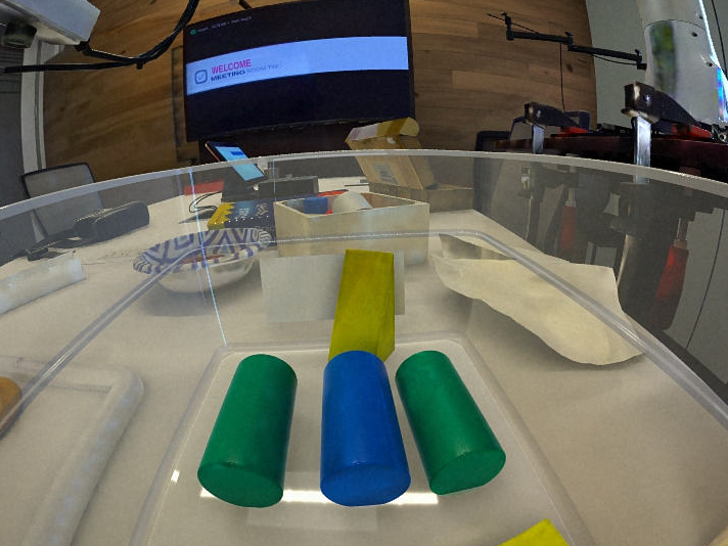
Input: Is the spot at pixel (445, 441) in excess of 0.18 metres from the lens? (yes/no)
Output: no
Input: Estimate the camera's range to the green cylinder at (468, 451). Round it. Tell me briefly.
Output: 0.09 metres, roughly.
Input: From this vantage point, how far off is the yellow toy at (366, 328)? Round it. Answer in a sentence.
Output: That's 0.17 metres.
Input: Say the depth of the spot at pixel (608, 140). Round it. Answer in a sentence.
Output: That's 0.24 metres.
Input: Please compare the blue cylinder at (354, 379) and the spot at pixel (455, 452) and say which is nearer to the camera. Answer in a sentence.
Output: The nearer one is the spot at pixel (455, 452).
